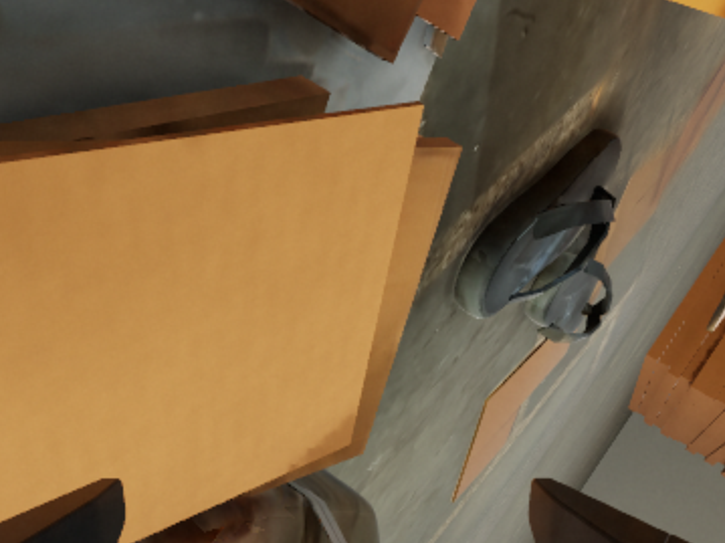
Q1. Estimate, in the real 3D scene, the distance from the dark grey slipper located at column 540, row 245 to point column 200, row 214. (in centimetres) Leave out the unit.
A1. 51.0

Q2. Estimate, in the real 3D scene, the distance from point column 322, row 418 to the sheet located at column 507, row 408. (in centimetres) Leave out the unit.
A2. 83.7

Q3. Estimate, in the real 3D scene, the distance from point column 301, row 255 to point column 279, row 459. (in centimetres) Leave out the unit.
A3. 9.8

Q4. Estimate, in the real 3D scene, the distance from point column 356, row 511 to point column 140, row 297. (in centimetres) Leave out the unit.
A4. 26.0

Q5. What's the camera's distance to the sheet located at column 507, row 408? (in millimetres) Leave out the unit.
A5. 1062

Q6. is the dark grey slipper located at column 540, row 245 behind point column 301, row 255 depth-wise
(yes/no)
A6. Yes.

